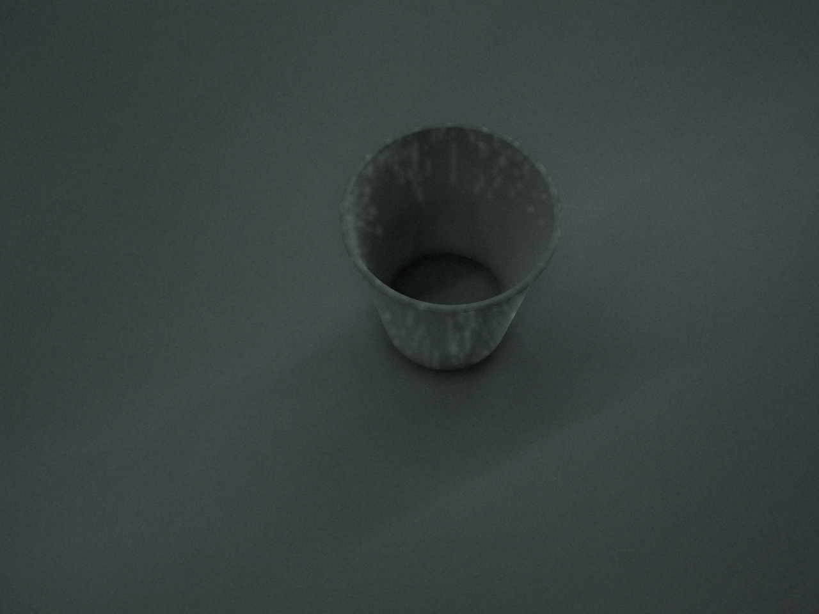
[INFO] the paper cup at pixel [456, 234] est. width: 2.8 in.
